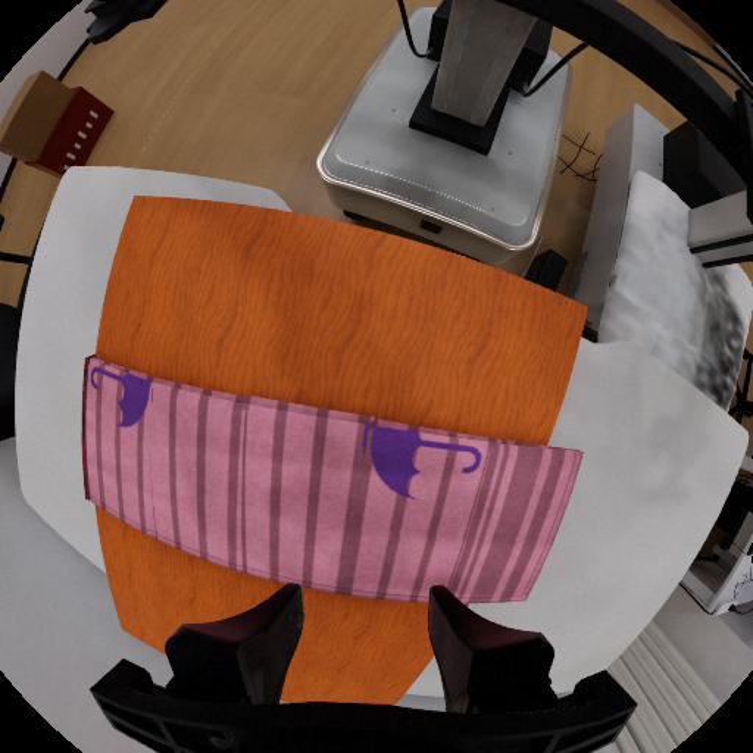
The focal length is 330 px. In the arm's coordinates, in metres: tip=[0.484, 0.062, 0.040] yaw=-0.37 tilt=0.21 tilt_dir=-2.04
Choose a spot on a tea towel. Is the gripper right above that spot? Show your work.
Tea towel: at (347, 533)
Where the gripper would land: (371, 518)
Gap right in the picture ≈ -0.016 m
Gap up in the picture ≈ -0.012 m
Picture right, in the arm's axes = (cos(yaw), sin(yaw)) = (cos(-0.37), sin(-0.37)) = (0.932, -0.362)
Picture up, in the arm's axes = (-sin(yaw), cos(yaw)) = (0.362, 0.932)
Move = gap right * picture right + gap up * picture up = -0.016 * (0.932, -0.362) + (-0.012) * (0.362, 0.932) = (-0.019, -0.005) m
Goal = tip + move = (0.484, 0.062) + (-0.019, -0.005) = (0.465, 0.057) m
Length of the move = sqrt((-0.019)^2 + (-0.005)^2) = 0.01965 m
Lined up (within 0.02 m)? 0.01965 < 0.02, so yes
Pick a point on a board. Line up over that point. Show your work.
Board: at (511, 350)
Where the gripper would land: (371, 518)
Gap right in the picture ≈ 0.090 m
Gap up in the picture ≈ 0.110 m
Picture right, in the arm's axes = (cos(yaw), sin(yaw)) = (cos(-0.37), sin(-0.37)) = (0.932, -0.362)
Picture up, in the arm's axes = (-sin(yaw), cos(yaw)) = (0.362, 0.932)
Move = gap right * picture right + gap up * picture up = 0.090 * (0.932, -0.362) + 0.110 * (0.362, 0.932) = (0.124, 0.070) m
Goal = tip + move = (0.484, 0.062) + (0.124, 0.070) = (0.608, 0.132) m
Length of the move = sqrt(0.124^2 + 0.070^2) = 0.142 m
Already lined up (within 0.02 m)? 0.142 >= 0.02, so no
